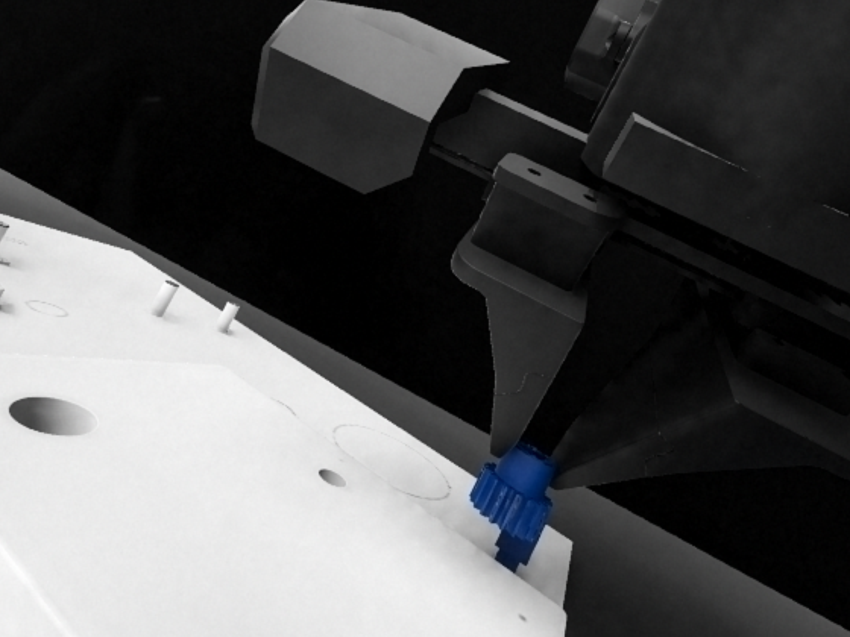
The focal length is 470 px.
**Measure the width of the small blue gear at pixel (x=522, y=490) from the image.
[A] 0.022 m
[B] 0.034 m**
A

